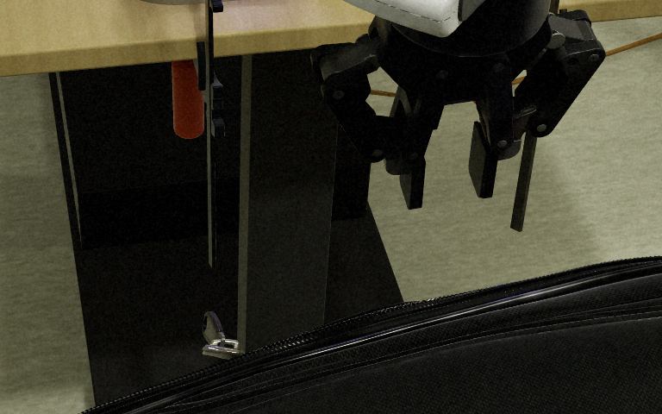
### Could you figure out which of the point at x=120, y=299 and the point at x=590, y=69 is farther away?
the point at x=120, y=299

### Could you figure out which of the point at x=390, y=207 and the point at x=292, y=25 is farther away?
the point at x=390, y=207

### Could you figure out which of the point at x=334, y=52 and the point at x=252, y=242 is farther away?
the point at x=252, y=242

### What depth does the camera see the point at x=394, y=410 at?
661 mm

